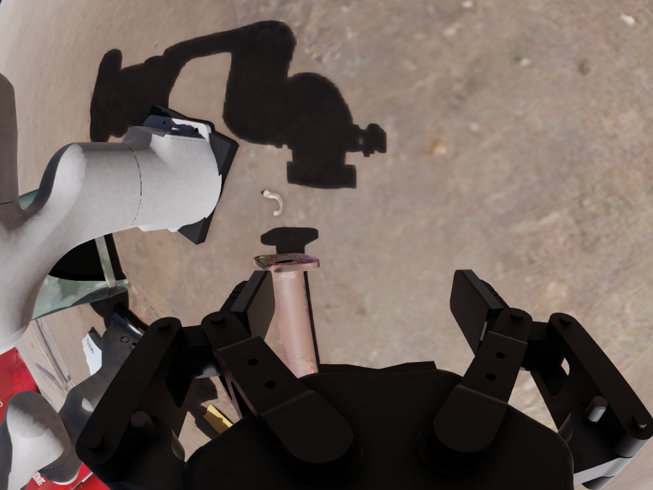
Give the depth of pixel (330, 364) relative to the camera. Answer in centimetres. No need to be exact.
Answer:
8 centimetres
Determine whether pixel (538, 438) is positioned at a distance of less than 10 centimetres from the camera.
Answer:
yes
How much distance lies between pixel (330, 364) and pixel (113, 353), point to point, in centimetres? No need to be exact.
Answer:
66 centimetres
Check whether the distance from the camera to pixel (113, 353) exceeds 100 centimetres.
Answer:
no
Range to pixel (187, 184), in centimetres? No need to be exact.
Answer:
37 centimetres
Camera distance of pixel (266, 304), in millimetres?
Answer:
124 millimetres
